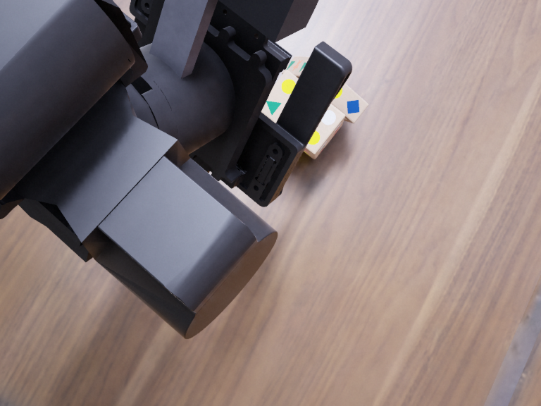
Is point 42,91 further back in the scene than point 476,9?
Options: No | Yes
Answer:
No
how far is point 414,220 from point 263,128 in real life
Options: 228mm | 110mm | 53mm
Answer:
228mm
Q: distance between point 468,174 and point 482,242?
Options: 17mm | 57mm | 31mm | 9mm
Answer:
57mm
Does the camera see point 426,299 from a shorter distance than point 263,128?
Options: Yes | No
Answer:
No
